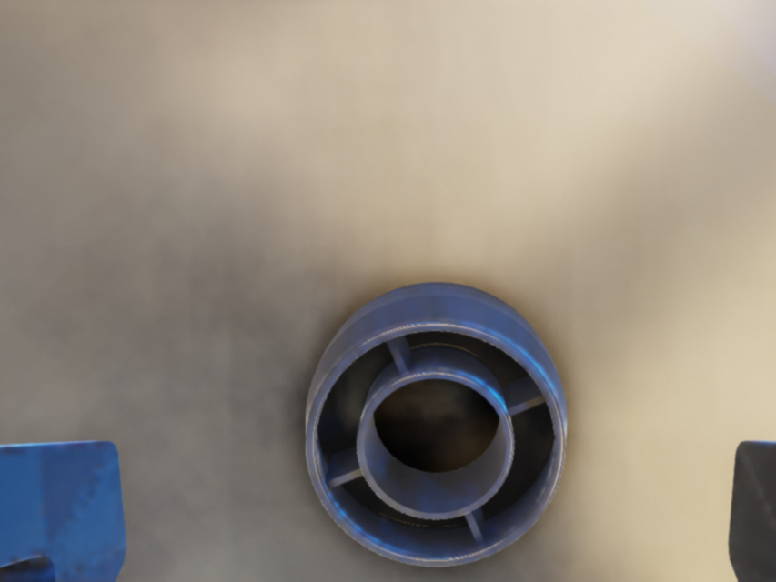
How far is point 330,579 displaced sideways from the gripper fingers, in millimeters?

Left 19 mm.

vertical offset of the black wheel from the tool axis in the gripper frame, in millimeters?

Down 15 mm.

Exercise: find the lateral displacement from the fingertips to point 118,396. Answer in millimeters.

Left 57 mm.

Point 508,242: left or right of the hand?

Right.

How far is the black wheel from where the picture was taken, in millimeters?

Roughly 112 mm.

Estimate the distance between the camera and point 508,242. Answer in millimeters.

Roughly 126 mm.

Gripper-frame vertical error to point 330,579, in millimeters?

Down 41 mm.

